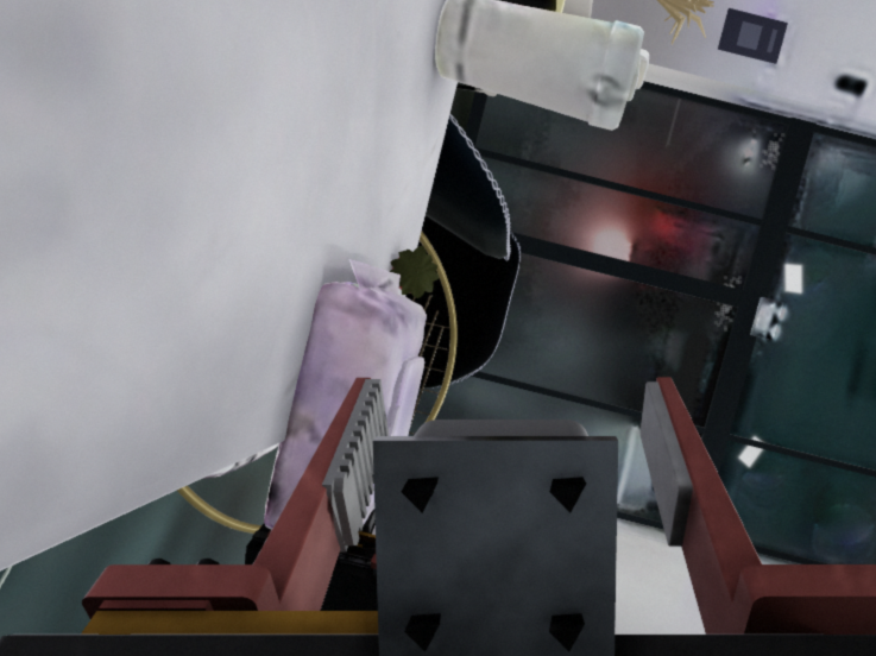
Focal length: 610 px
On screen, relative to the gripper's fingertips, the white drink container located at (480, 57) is higher.
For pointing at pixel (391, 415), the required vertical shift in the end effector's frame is down.
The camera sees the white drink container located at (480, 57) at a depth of 491 millimeters.
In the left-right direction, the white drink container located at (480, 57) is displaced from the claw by 33 millimeters left.
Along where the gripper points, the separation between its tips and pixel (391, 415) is 187 millimeters.
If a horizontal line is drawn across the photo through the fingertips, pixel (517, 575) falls below it.
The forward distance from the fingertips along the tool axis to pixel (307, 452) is 156 millimeters.
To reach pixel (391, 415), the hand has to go left.
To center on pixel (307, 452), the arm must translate left.
